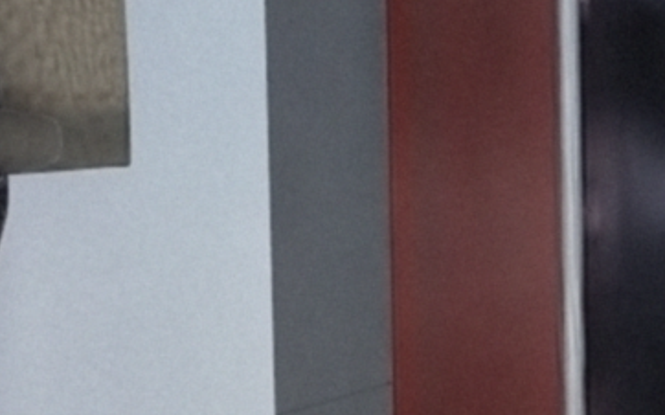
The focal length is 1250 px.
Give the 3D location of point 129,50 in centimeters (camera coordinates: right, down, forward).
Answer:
(-6.3, -4.9, 39.3)

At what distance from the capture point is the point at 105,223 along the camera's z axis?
1.264ft

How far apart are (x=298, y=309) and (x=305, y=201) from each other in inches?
6.54

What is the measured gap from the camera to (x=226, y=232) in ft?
1.430

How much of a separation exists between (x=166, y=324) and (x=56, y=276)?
52 millimetres

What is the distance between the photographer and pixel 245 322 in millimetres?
445

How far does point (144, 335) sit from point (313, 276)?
60.76 inches

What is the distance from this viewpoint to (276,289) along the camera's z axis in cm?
185.7

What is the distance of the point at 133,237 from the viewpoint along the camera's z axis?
39.6 cm

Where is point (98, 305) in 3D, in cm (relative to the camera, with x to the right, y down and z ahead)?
(-7.0, 3.0, 38.3)

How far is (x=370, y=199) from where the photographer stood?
2091 mm

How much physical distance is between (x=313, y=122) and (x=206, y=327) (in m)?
1.525

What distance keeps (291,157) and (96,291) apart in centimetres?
151.1

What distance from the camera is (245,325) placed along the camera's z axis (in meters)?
0.445

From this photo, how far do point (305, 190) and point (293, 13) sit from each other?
270 mm

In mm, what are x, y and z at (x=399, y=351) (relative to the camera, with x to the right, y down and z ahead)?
(117, 251, 2177)

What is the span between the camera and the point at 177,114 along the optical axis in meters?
0.413

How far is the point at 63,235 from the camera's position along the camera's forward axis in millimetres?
370
